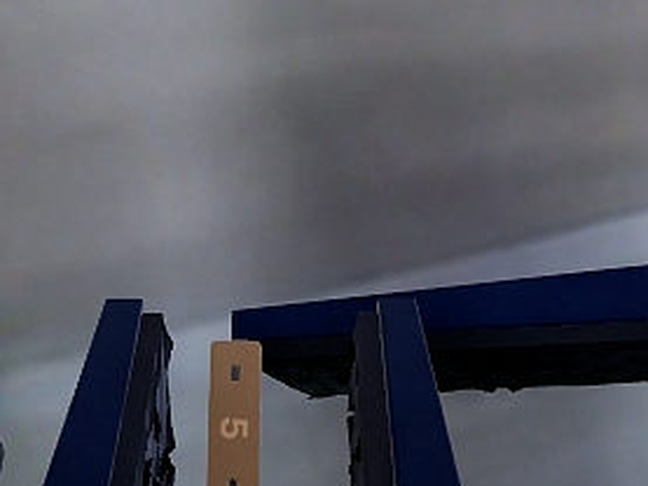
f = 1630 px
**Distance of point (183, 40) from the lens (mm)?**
From the viewpoint of this photo, point (183, 40) is 276 millimeters away.

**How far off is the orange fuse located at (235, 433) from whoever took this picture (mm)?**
Along the camera's viewing axis, the orange fuse located at (235, 433) is 171 millimeters out.

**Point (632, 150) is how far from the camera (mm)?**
Measured from the camera, point (632, 150) is 342 millimeters away.

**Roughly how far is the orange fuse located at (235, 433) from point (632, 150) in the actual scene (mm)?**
The orange fuse located at (235, 433) and point (632, 150) are 190 millimeters apart.

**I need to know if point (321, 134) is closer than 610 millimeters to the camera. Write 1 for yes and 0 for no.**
1

